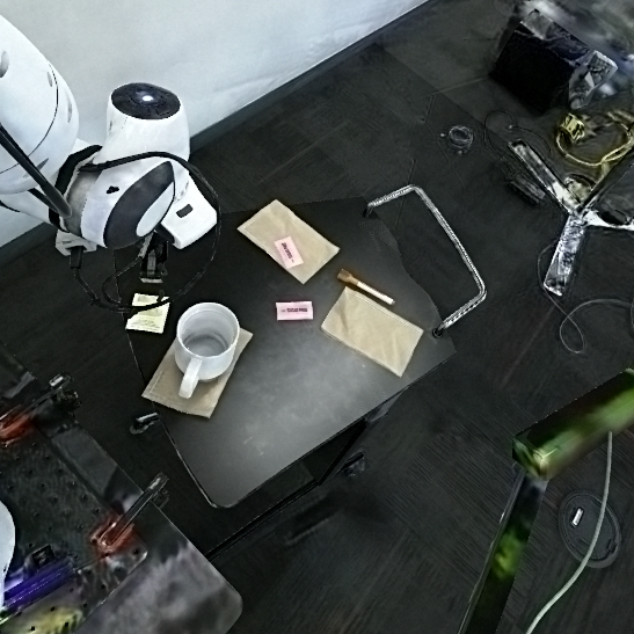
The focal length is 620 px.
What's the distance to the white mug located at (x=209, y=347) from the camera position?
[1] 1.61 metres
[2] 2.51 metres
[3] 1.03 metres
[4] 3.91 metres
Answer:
3
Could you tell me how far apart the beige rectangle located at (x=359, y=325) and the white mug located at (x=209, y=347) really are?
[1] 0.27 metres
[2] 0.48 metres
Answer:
1
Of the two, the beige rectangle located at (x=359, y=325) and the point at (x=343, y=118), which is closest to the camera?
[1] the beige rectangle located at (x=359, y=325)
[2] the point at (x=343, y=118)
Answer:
1
